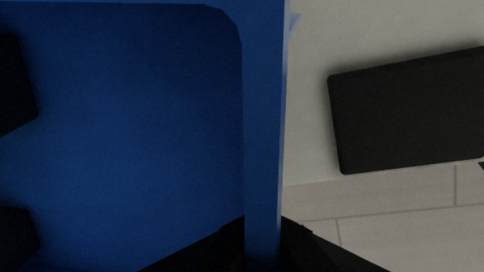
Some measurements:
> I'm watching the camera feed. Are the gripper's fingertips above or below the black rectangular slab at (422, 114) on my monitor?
below
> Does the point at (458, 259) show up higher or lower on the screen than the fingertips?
lower
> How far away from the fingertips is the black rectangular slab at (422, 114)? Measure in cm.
13.3 cm
